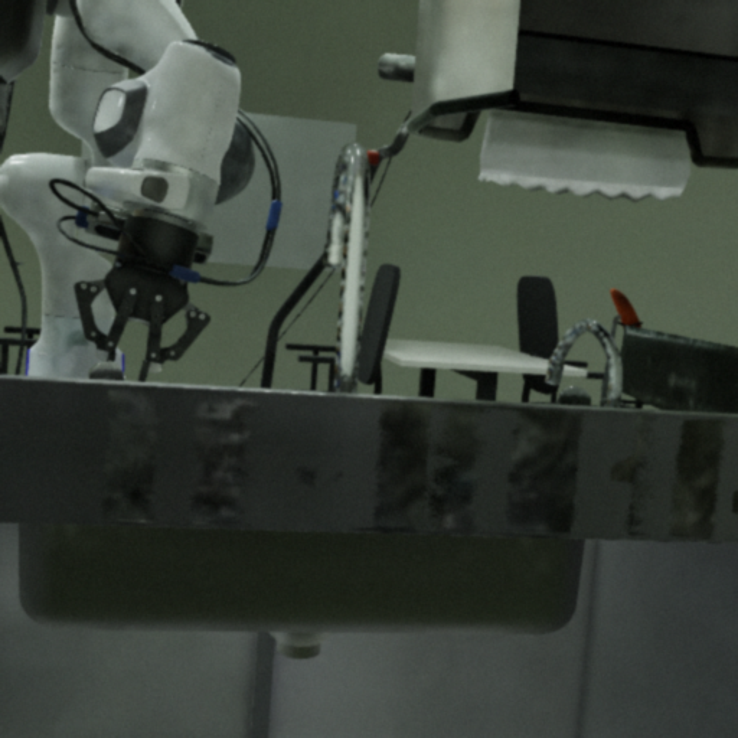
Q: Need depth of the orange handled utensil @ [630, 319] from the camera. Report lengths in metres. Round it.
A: 1.2 meters
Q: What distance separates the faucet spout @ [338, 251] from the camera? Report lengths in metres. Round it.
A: 0.9 meters
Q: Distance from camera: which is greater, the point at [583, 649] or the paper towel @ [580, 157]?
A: The point at [583, 649]
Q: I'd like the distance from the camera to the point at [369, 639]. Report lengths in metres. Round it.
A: 1.3 meters
